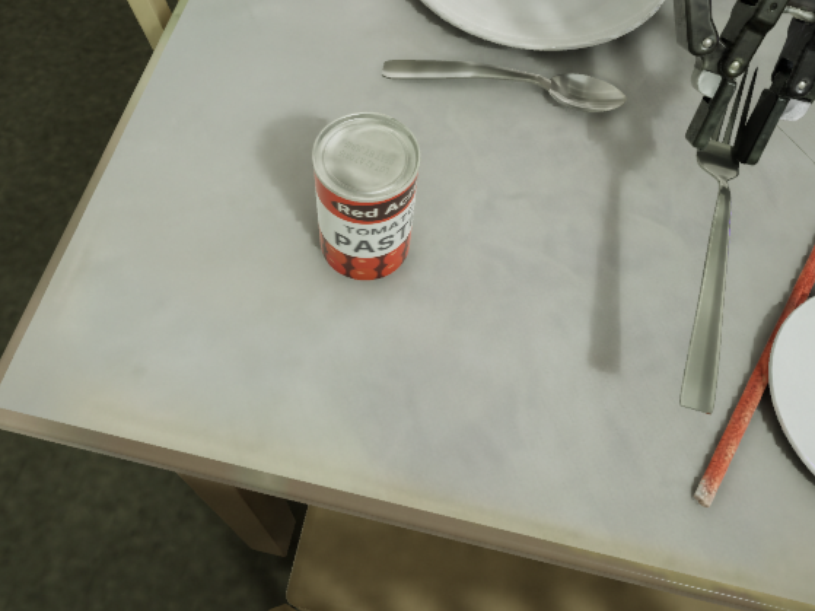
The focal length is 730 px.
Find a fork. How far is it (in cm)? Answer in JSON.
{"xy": [703, 392], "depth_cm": 33.9}
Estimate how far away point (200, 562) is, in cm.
105.6
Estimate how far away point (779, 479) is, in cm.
38.1
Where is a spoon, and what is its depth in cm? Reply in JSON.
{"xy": [594, 98], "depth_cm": 49.3}
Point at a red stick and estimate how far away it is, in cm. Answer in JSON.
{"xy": [804, 282], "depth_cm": 42.9}
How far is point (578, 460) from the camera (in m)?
0.383
